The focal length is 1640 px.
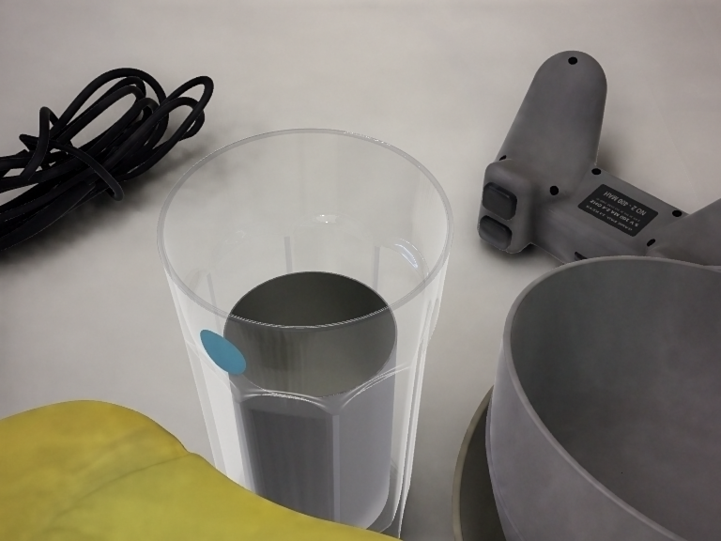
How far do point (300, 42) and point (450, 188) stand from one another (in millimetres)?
133

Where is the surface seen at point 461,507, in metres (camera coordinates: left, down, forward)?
(-0.035, 0.082, 0.568)

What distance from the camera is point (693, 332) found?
61.9cm

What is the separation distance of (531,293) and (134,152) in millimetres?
272

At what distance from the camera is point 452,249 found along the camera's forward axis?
72.6 cm

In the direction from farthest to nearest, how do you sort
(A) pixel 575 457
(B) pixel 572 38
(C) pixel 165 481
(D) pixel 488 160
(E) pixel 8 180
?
(B) pixel 572 38
(D) pixel 488 160
(E) pixel 8 180
(A) pixel 575 457
(C) pixel 165 481

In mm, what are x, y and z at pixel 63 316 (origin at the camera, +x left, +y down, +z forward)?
(127, 20, 700)

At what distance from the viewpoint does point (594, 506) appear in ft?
1.59

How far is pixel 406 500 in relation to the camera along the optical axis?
0.63 metres

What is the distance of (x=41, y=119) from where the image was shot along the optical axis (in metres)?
0.72

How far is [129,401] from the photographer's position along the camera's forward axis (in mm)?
666

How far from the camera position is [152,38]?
0.84 metres

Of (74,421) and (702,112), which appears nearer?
(74,421)

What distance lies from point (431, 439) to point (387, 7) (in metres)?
0.29

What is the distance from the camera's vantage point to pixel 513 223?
2.326 feet

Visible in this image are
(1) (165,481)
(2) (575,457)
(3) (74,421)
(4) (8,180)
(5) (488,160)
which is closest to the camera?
(1) (165,481)

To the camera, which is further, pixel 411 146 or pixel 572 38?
pixel 572 38

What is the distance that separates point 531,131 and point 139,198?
18.1cm

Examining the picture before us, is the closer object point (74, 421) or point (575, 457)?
point (74, 421)

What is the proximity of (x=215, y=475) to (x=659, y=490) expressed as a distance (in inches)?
7.85

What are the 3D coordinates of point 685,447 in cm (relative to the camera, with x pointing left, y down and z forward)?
(-12.2, 6.7, 61.9)

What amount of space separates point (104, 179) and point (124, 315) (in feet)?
0.22

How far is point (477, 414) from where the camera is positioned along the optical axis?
1.952 feet
